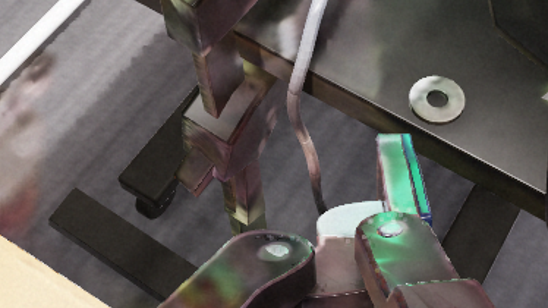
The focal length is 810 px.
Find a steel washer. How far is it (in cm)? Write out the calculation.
Pixel: (416, 99)
Edges: (409, 101), (464, 101)
Size in the image = 464 - 409 = 55 px
Actual size ≈ 1.9 cm
Depth = focal length × actual size / size in the image = 810 × 1.9 / 55 = 28.0 cm
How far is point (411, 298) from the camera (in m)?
0.099
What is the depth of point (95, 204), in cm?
108.8
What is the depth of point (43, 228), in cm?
117.3
